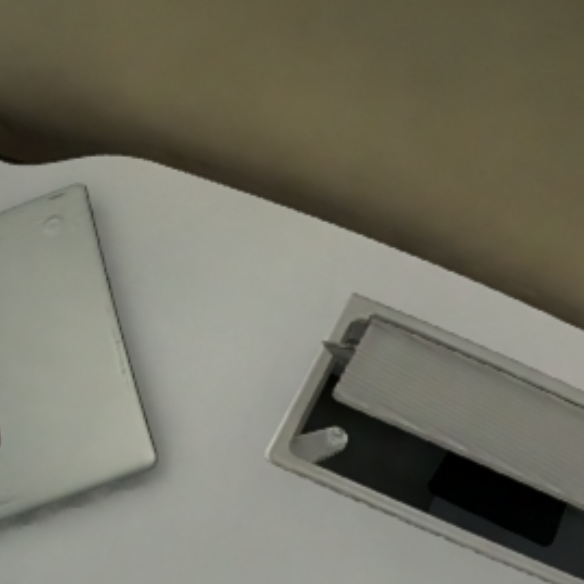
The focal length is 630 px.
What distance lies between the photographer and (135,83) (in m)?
0.50

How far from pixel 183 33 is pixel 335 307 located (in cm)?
23.0

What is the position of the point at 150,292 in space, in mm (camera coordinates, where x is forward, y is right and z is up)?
(465, -105, 2)

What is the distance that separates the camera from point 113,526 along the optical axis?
0.38 metres

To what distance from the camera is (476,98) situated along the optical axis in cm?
36.6

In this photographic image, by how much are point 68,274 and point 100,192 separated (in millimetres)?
97

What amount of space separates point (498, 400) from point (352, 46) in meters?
0.25

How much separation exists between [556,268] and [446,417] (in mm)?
165

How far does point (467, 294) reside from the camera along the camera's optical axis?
463 millimetres

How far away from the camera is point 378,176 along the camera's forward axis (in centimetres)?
47.0

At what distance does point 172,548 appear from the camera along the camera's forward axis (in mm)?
372

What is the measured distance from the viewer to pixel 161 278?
471mm

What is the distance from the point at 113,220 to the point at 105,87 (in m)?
0.12

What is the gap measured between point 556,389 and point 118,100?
43.0 cm

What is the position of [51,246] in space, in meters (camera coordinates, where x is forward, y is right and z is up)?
(0.462, -0.184, 0.040)

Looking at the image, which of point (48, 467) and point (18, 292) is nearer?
point (48, 467)

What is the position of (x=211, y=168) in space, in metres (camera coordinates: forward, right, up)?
(0.558, -0.071, 0.112)

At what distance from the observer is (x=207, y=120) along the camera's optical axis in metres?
0.50

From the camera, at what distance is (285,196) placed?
1.789 feet
